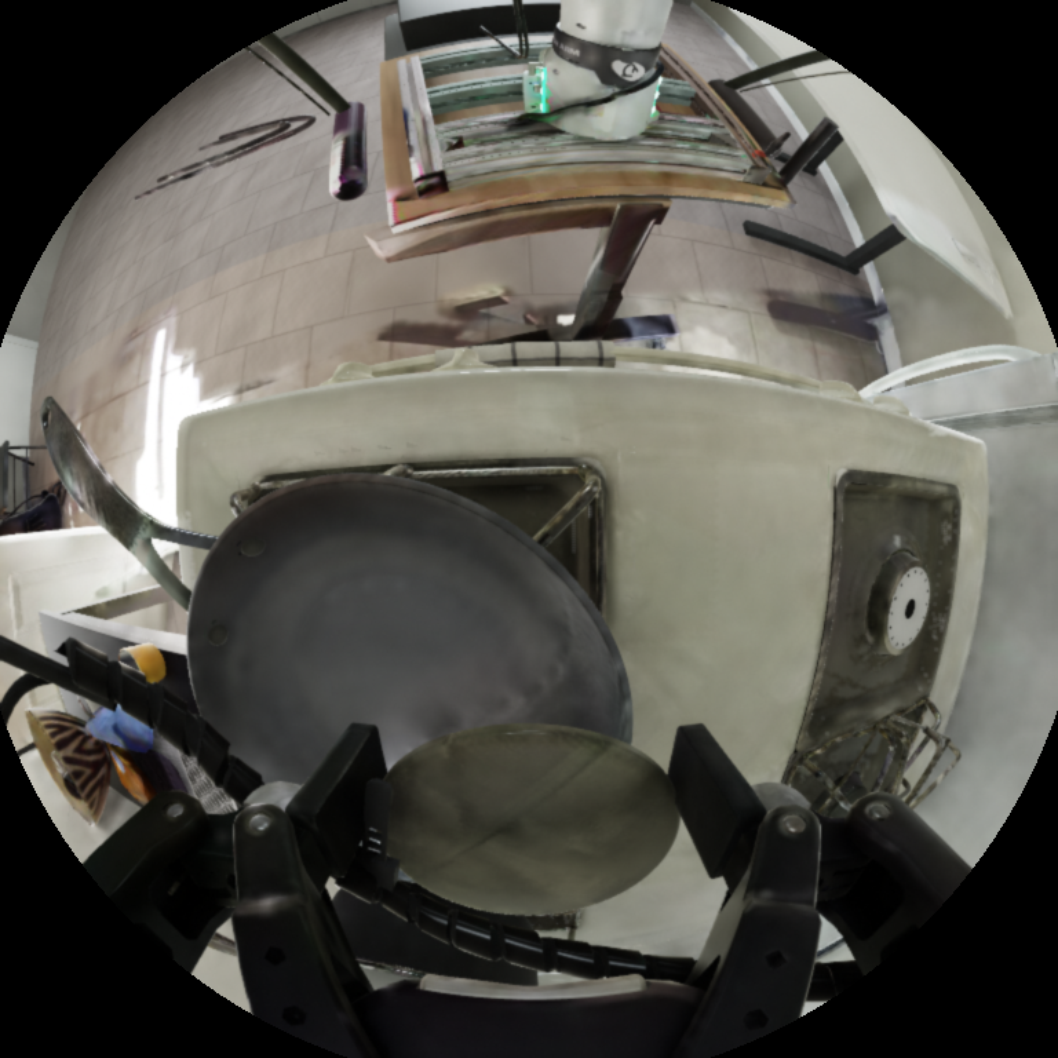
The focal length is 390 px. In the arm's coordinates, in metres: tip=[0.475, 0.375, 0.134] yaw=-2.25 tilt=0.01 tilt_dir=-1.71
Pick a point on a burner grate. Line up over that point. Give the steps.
Burner grate: pixel (575, 503)
Where the gripper would land: (526, 649)
Gap right in the picture ≈ 0.021 m
Gap up in the picture ≈ 0.065 m
Picture right, in the arm's axes = (cos(yaw), sin(yaw)) = (cos(-2.25), sin(-2.25)) = (-0.628, -0.778)
Picture up, in the arm's axes = (-sin(yaw), cos(yaw)) = (0.778, -0.628)
Move = gap right × picture right + gap up × picture up = 0.021 × (-0.628, -0.778) + 0.065 × (0.778, -0.628) = (0.037, -0.057) m
New position = tip + move = (0.475, 0.375) + (0.037, -0.057) = (0.512, 0.318) m
Length of the move = √(0.037² + (-0.057)²) = 0.068 m
Lined up to begin with (within 0.02 m)? 0.068 ≥ 0.02, so no
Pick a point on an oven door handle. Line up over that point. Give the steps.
Oven door handle: pixel (712, 361)
Where the gripper would land: (526, 649)
Gap right in the picture ≈ 0.182 m
Gap up in the picture ≈ 0.205 m
Picture right, in the arm's axes = (cos(yaw), sin(yaw)) = (cos(-2.25), sin(-2.25)) = (-0.628, -0.778)
Picture up, in the arm's axes = (-sin(yaw), cos(yaw)) = (0.778, -0.628)
Move = gap right × picture right + gap up × picture up = 0.182 × (-0.628, -0.778) + 0.205 × (0.778, -0.628) = (0.045, -0.270) m
New position = tip + move = (0.475, 0.375) + (0.045, -0.270) = (0.520, 0.105) m
Length of the move = √(0.045² + (-0.270)²) = 0.274 m
Lined up to begin with (within 0.02 m)? 0.274 ≥ 0.02, so no
